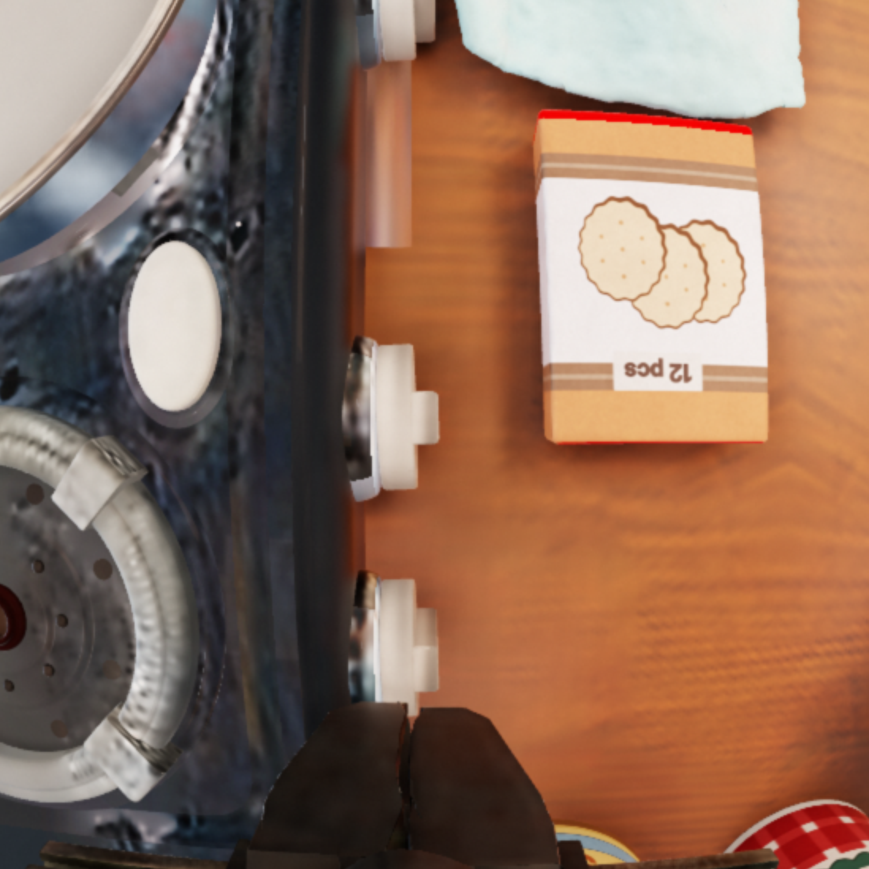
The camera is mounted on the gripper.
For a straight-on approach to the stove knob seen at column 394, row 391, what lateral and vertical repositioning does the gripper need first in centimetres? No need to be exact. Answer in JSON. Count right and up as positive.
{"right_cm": 0, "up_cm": 6}
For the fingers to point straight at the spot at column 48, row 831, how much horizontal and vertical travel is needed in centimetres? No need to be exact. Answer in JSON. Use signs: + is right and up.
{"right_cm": -8, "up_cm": -2}
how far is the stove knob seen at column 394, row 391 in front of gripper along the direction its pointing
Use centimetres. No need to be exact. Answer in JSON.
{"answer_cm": 2}
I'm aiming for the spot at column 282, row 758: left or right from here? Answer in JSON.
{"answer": "left"}
